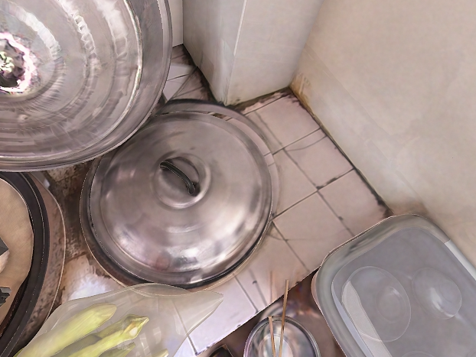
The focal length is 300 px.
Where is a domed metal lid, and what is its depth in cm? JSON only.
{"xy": [210, 219], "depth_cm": 67.4}
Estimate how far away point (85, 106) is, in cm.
59.1
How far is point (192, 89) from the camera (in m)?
0.931
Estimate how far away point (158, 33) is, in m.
0.579
